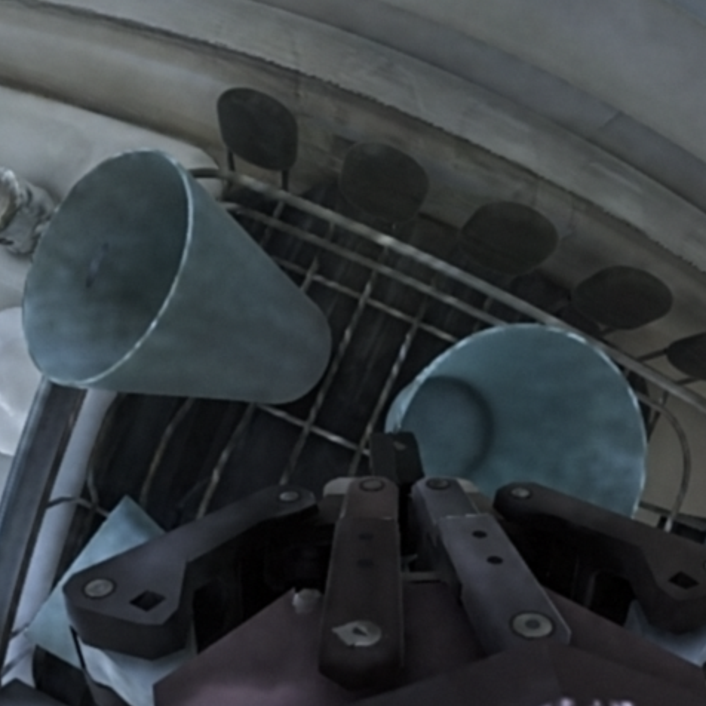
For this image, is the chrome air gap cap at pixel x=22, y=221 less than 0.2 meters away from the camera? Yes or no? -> No
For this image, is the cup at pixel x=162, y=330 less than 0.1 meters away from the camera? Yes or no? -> No
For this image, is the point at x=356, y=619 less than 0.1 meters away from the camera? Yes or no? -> Yes
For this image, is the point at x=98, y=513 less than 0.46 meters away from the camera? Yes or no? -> Yes
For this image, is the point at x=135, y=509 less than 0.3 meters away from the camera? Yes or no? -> Yes
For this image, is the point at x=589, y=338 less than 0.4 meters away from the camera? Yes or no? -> Yes
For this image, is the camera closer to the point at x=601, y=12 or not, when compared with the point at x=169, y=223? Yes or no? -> Yes
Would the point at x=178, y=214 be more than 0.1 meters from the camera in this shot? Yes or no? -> Yes
